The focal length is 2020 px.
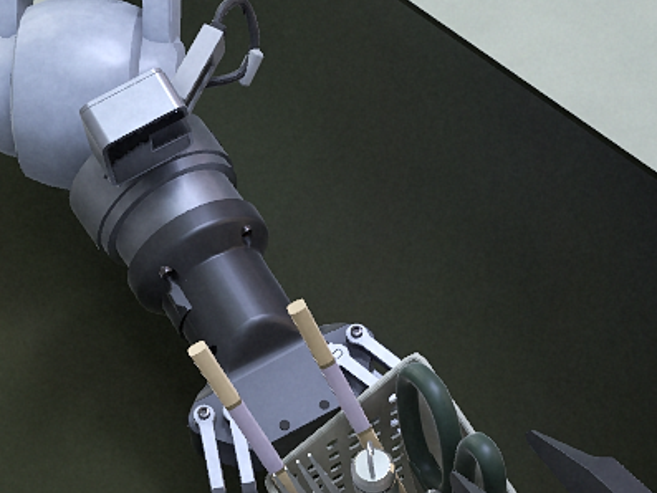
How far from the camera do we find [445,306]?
1013 millimetres

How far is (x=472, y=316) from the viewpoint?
1.009 metres

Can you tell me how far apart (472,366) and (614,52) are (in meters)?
1.046

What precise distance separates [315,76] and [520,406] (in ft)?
0.729

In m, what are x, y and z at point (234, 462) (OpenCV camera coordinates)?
(-0.042, 0.096, 0.896)

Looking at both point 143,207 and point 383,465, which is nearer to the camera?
point 383,465

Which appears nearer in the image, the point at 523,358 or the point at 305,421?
the point at 305,421

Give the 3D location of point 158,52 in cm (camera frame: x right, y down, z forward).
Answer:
(-8.1, -9.2, 95.9)

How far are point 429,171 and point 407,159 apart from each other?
0.044 feet

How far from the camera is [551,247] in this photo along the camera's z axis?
1.027 m

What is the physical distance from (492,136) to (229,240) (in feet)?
0.672

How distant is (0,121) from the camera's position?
960 mm

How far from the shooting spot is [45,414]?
99.2 cm

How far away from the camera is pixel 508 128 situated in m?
1.065

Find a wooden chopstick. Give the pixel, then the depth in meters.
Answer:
(351, 407), 0.805 meters

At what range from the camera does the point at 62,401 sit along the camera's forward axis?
0.996 meters

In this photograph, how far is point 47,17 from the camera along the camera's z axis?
954 mm

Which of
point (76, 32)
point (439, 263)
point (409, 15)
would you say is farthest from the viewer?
point (409, 15)
